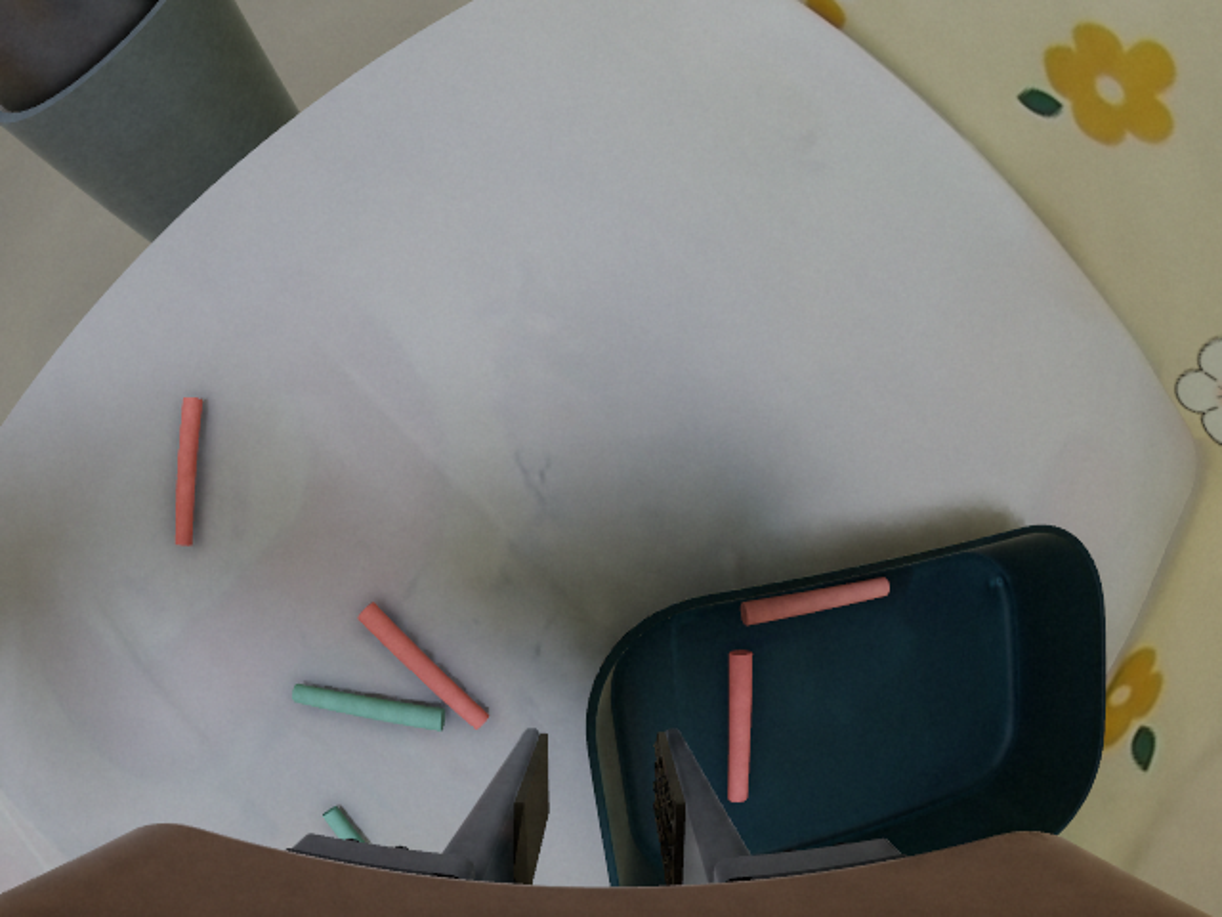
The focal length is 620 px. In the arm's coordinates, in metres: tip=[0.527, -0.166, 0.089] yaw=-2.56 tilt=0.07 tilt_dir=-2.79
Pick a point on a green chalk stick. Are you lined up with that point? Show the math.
Green chalk stick: at (377, 713)
Spot straight below the gripper: (594, 723)
Gap right in the image ≈ -0.095 m
Gap up in the image ≈ -0.017 m
Image right, in the arm's axes = (cos(yaw), sin(yaw)) = (cos(-2.56), sin(-2.56)) = (-0.836, -0.549)
Image up, in the arm's axes = (-sin(yaw), cos(yaw)) = (0.549, -0.836)
Move = gap right * image right + gap up * image up = -0.095 * (-0.836, -0.549) + (-0.017) * (0.549, -0.836) = (0.070, 0.066) m
New position = tip + move = (0.527, -0.166) + (0.070, 0.066) = (0.597, -0.100) m
Length of the move = sqrt(0.070^2 + 0.066^2) = 0.096 m
Lined up (within 0.02 m)? 0.096 >= 0.02, so no
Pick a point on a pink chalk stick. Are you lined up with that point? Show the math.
Pink chalk stick: at (193, 405)
Spot straight below the gripper: (594, 723)
Gap right in the image ≈ -0.197 m
Gap up in the image ≈ 0.123 m
Image right, in the arm's axes = (cos(yaw), sin(yaw)) = (cos(-2.56), sin(-2.56)) = (-0.836, -0.549)
Image up, in the arm's axes = (-sin(yaw), cos(yaw)) = (0.549, -0.836)
Move = gap right * image right + gap up * image up = -0.197 * (-0.836, -0.549) + 0.123 * (0.549, -0.836) = (0.232, 0.005) m
New position = tip + move = (0.527, -0.166) + (0.232, 0.005) = (0.759, -0.161) m
Length of the move = sqrt(0.232^2 + 0.005^2) = 0.232 m
Lined up (within 0.02 m)? 0.232 >= 0.02, so no
